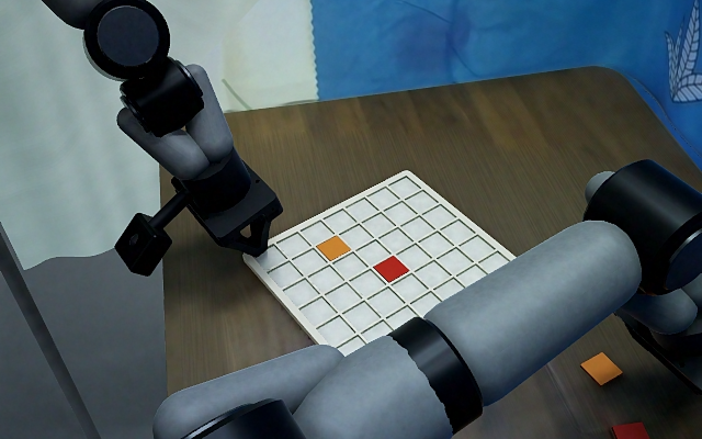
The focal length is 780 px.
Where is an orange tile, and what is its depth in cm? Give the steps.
Location: (593, 369)
Edge pixels: (590, 358), (612, 380)
Span in the image = √((612 - 590)² + (380 - 358)²) = 31 px
Physical span ≈ 2.6 cm
Depth = focal length · physical span / span in the image = 780 · 2.6 / 31 = 65.4 cm
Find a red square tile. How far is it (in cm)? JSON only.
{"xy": [393, 271], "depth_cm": 76.4}
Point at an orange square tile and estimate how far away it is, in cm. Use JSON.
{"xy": [330, 251], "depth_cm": 78.6}
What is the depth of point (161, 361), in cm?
161.4
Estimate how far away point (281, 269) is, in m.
0.775
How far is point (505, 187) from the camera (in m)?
0.860
